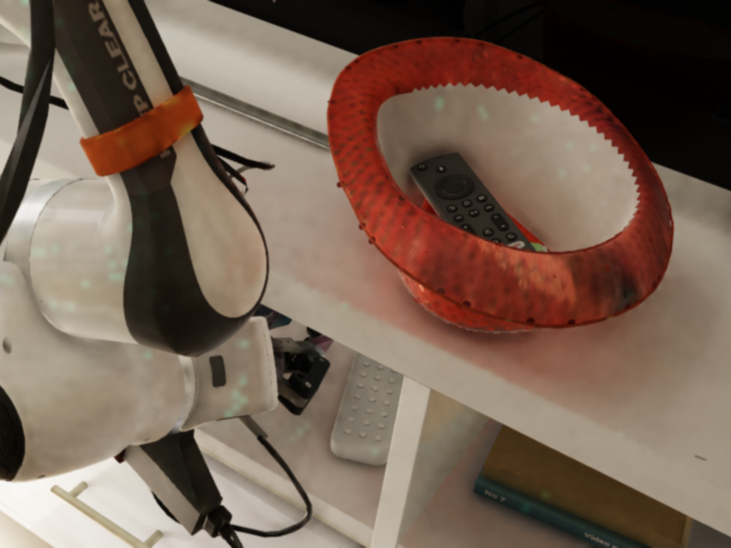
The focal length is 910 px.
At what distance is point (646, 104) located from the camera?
68.9 cm

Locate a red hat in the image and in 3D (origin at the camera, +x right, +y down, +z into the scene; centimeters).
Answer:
[579,173], at (14.5, -6.8, 61.9)

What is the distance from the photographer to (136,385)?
55.4 centimetres

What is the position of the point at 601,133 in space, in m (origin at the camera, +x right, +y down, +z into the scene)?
(0.156, -0.093, 0.606)

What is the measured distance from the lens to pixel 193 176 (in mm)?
478

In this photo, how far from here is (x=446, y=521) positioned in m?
0.703

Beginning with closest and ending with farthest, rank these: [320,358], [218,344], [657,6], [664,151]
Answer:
1. [218,344]
2. [657,6]
3. [664,151]
4. [320,358]

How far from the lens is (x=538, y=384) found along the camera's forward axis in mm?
545

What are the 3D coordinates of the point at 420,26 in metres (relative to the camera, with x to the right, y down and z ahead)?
(0.045, -0.205, 0.755)

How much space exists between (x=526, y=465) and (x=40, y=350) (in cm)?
38.6

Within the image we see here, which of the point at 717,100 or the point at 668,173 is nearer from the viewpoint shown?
the point at 717,100

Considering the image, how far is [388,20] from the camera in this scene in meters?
0.767

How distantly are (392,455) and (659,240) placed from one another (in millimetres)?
231

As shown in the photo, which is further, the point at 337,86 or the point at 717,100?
the point at 717,100

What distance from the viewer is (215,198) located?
1.603ft

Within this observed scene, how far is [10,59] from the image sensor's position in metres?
0.807

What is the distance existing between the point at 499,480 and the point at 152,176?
1.307 ft

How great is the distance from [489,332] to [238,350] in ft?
0.537
